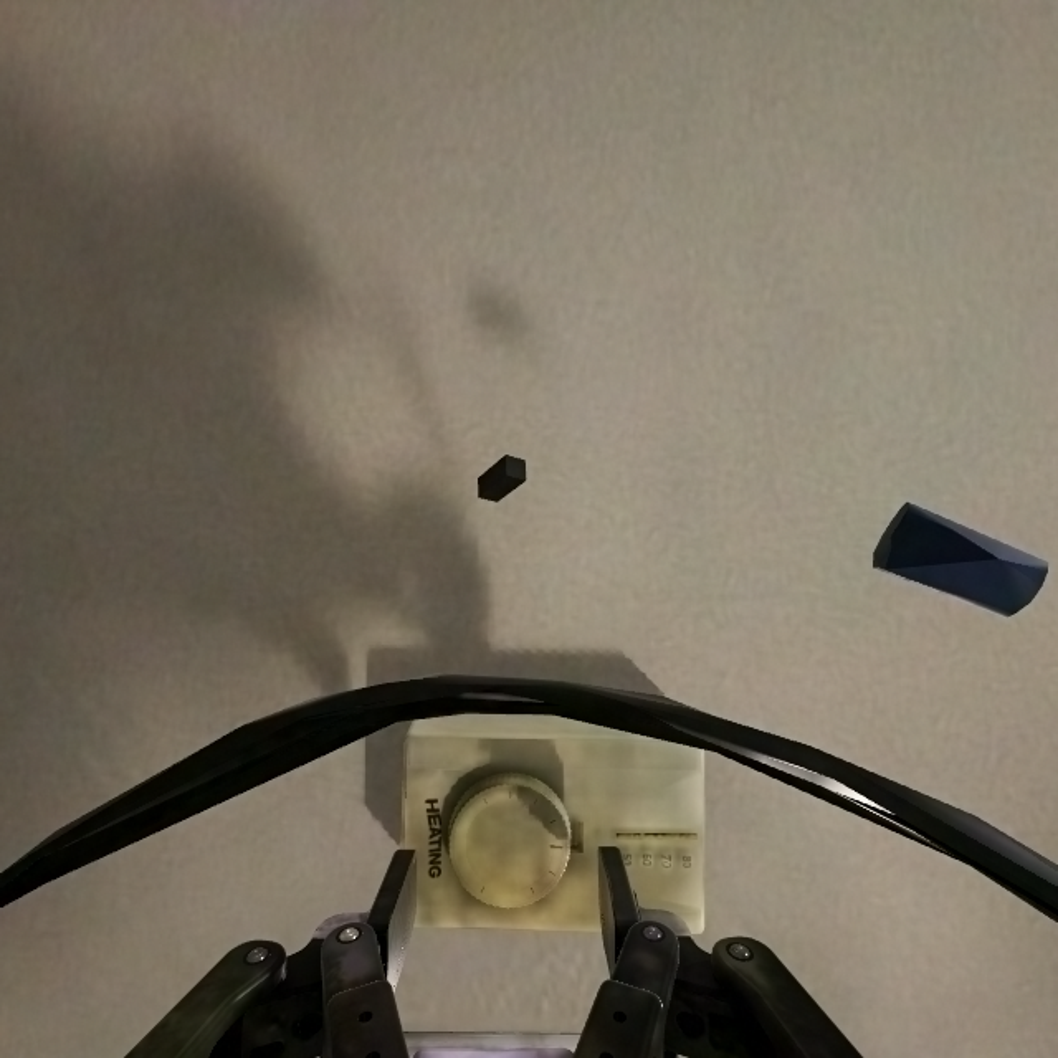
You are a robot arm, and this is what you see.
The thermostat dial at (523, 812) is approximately 4.3 cm in width.
